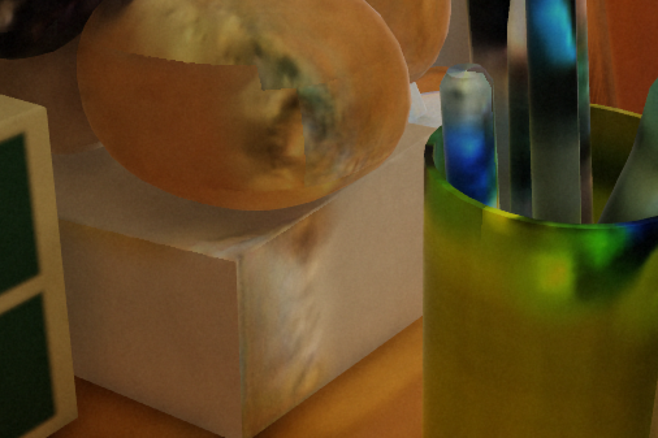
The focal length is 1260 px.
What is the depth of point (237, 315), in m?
0.367
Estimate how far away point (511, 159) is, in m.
0.293
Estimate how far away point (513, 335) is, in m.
0.273
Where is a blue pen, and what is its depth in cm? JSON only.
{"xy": [464, 159], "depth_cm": 27.0}
